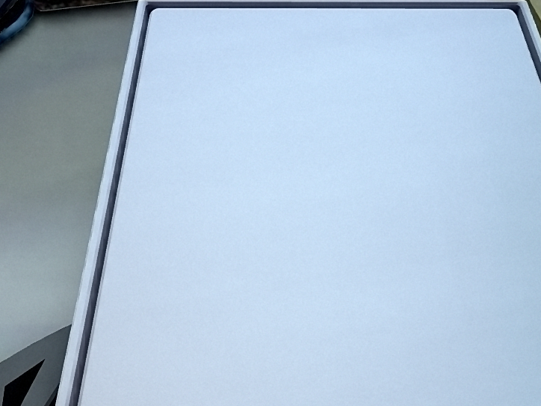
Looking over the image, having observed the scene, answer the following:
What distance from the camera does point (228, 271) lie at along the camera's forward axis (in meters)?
0.098

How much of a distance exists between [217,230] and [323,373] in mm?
28

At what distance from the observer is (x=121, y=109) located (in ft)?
0.386

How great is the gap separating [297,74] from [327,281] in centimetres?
4.6

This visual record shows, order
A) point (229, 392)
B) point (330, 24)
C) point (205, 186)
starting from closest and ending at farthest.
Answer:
point (229, 392), point (205, 186), point (330, 24)

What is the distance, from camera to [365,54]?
0.127 meters

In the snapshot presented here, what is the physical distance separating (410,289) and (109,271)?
0.046 metres

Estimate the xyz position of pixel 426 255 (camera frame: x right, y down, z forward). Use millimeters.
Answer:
(24, 8, 99)

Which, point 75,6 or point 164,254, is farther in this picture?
point 75,6

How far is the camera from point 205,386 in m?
0.087

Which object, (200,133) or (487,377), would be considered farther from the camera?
(200,133)

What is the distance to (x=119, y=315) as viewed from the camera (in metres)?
0.093

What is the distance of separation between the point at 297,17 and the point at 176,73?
29 millimetres

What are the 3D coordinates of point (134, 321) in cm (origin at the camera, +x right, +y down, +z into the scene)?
(-2.0, 1.7, 9.3)

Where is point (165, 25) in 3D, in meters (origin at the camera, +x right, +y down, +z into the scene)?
(-0.022, -0.037, 0.133)

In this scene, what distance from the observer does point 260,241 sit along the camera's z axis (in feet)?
0.331

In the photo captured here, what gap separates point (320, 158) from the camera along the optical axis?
11.1 centimetres

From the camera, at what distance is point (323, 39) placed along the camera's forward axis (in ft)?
0.427

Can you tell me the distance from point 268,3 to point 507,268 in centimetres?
7.5

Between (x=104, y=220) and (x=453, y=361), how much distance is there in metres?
0.058

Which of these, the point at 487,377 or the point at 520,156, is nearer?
the point at 487,377

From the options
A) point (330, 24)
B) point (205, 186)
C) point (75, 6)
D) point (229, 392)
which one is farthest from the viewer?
point (75, 6)

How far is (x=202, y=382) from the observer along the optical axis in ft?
0.286
